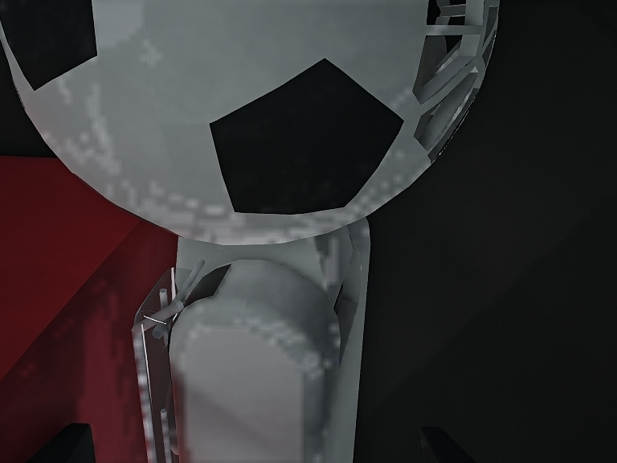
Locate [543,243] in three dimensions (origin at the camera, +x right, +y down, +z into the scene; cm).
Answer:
(4.5, 0.2, 14.9)

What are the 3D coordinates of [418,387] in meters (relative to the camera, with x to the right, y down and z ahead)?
(0.024, 0.034, 0.168)

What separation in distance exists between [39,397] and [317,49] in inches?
2.26

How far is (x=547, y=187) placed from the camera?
0.470ft

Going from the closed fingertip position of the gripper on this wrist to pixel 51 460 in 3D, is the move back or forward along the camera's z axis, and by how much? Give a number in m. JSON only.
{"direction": "back", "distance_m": 0.018}

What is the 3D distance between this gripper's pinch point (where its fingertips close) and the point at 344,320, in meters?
0.030

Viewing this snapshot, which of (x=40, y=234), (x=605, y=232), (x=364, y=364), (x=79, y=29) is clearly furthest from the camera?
(x=364, y=364)

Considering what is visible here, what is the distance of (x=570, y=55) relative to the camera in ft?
0.431

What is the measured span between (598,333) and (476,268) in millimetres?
29

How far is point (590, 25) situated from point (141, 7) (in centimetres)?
8.6

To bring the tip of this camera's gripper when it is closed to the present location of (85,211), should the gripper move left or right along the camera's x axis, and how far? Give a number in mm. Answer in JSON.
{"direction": "left", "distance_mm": 30}

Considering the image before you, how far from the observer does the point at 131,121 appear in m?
0.077

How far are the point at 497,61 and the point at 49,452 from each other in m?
0.095

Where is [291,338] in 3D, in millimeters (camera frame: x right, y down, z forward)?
(-2, 14, 103)

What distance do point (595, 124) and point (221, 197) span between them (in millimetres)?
82

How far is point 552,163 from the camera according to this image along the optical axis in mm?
141

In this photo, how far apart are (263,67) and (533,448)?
0.132 m

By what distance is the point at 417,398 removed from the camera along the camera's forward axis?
0.170 m

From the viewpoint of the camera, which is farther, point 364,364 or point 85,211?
point 364,364

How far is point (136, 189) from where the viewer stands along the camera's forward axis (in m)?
0.086

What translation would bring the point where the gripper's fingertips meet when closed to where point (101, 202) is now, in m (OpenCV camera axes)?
(-0.028, -0.037, 0.021)

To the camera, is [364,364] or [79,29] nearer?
[79,29]

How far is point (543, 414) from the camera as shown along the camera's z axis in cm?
16.9

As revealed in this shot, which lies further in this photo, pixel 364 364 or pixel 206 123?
pixel 364 364

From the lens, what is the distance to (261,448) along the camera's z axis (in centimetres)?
11.5

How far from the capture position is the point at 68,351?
0.102 m

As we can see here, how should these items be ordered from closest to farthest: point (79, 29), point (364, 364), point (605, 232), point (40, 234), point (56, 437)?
point (79, 29) < point (56, 437) < point (40, 234) < point (605, 232) < point (364, 364)
